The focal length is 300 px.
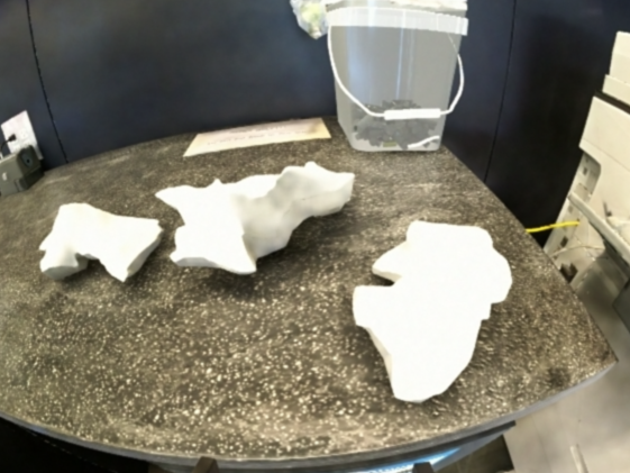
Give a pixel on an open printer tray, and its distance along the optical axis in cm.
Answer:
(581, 206), 22.0 cm

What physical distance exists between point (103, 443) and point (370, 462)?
271 mm

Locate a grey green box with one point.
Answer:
(7, 170)

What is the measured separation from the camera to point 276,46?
53.2 cm

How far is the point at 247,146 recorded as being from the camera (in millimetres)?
516

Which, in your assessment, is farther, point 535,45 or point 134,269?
point 535,45

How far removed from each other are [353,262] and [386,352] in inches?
4.96

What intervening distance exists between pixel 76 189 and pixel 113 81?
0.852ft

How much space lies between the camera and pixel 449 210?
331mm

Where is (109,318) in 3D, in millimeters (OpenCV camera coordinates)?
(-192, 74, 231)

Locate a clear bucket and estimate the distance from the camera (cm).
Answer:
(393, 81), 38.1 cm

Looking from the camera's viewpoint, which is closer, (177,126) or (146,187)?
(146,187)

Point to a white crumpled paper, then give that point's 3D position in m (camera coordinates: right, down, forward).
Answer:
(438,308), at (0.072, 0.042, 0.164)

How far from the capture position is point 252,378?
7.47 inches

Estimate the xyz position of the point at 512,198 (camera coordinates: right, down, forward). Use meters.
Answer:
(0.615, -0.125, 0.806)

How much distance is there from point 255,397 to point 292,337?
0.175 feet

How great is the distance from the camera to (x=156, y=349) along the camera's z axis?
207 millimetres

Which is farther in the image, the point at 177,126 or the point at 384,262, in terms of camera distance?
the point at 177,126

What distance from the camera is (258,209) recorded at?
20.3cm

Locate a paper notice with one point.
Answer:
[266, 130]

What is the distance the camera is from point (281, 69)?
1.849 ft

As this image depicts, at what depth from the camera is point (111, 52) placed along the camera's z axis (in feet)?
1.57
